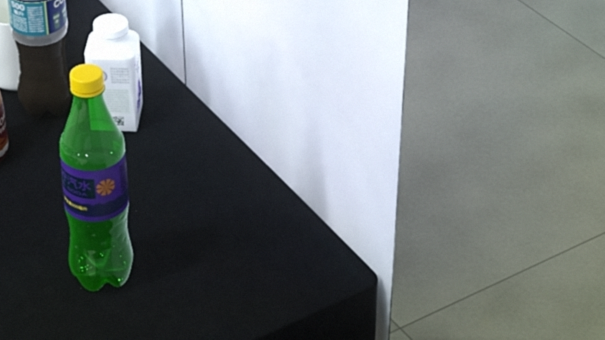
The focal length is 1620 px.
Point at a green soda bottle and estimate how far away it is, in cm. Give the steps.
Location: (111, 258)
Endpoints: (62, 179), (127, 174)
Apparent span = √((127 - 62)² + (179 - 174)²) = 65 px
Real span ≈ 6.1 cm
Distance = focal length · real span / apparent span = 1620 · 6.1 / 65 = 152.0 cm
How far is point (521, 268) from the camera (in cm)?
271.0
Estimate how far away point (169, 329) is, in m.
1.54
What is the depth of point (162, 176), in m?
1.73
